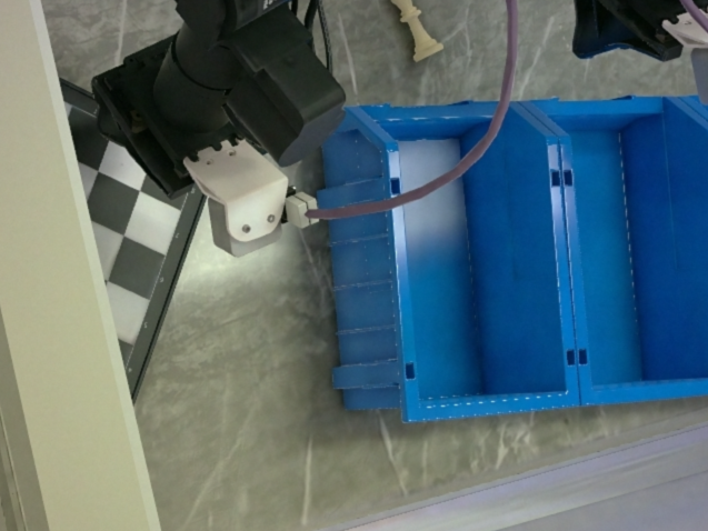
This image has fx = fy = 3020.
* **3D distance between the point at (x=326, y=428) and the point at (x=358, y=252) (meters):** 0.14
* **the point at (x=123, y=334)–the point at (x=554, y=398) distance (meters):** 0.33
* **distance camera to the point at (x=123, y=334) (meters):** 2.17
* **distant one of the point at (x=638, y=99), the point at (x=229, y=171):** point at (x=638, y=99)
